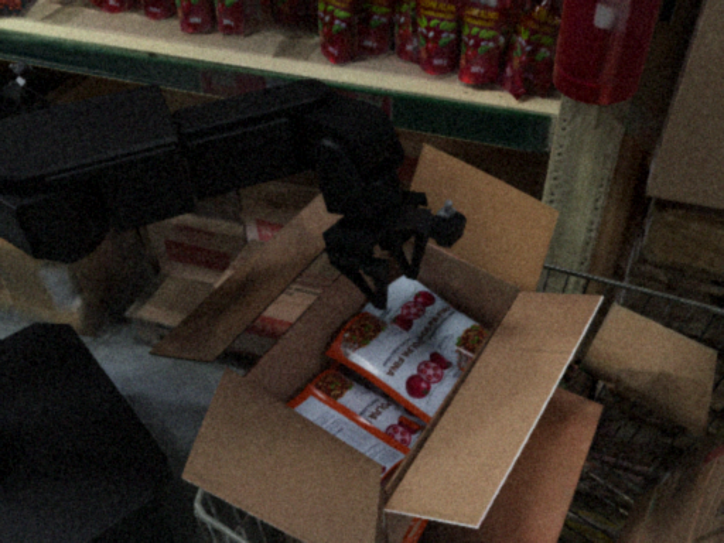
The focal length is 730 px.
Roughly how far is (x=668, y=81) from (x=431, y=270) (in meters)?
0.440

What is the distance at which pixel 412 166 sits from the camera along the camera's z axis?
1790 mm

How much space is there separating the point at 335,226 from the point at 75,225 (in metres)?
0.247

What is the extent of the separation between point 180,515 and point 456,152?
102.6 cm

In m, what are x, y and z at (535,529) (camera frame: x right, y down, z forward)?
(0.206, 0.307, 0.864)

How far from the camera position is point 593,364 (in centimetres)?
106.9

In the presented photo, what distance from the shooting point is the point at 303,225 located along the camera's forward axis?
901 millimetres

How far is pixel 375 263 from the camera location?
2.355 ft

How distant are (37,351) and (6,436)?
23.0cm

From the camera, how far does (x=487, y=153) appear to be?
5.534 feet

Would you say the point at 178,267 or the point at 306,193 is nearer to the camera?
the point at 306,193

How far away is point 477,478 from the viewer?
643 mm

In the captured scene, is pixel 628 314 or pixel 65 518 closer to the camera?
pixel 628 314

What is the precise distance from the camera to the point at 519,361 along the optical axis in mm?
742

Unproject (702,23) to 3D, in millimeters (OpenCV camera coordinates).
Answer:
(411, -300, 877)

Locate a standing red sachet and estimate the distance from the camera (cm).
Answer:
(478,60), 123.3 cm

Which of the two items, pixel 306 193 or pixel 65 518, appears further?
pixel 306 193

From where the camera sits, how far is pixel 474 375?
755 mm
